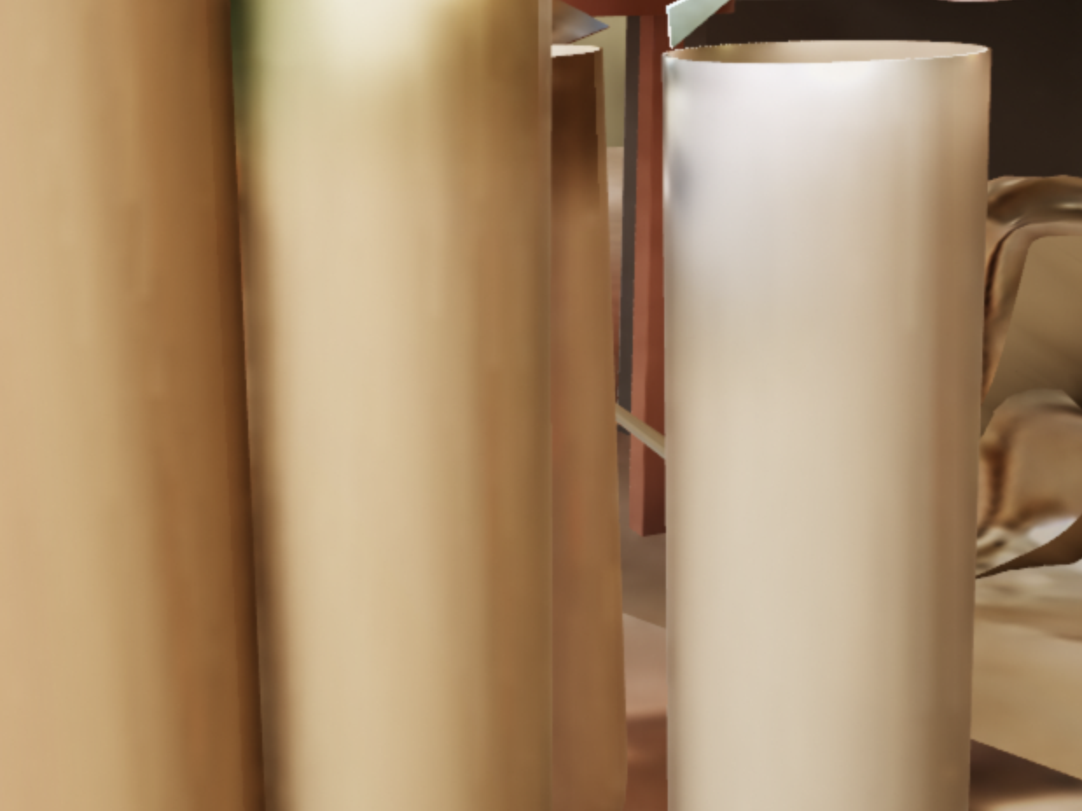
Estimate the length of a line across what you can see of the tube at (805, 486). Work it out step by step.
Actual size ~ 11.1 cm
Edge pixels: (666, 486), (978, 486)
Apparent size = 978 - 666 = 312 px
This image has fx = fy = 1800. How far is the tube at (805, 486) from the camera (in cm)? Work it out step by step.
Depth = focal length * actual size / apparent size = 1800 * 11.1 / 312 = 64.0 cm
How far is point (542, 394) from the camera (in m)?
0.62
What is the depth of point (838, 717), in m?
0.64
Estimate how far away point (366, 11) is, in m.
0.56
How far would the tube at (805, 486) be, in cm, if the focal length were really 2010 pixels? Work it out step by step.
Depth = focal length * actual size / apparent size = 2010 * 11.1 / 312 = 71.5 cm
